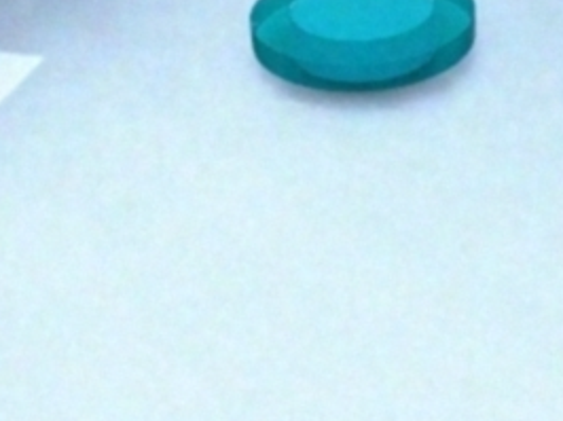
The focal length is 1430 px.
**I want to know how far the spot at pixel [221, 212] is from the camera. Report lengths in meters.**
0.158 metres.

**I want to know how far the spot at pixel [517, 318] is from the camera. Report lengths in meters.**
0.138 metres.

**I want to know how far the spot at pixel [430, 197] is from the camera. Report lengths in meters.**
0.157 metres.

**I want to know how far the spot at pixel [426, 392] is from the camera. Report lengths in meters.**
0.131 metres.

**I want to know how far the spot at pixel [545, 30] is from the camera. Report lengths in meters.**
0.186 metres.

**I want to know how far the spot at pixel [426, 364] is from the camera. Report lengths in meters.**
0.134 metres.

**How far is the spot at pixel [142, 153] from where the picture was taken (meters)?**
0.170 metres.

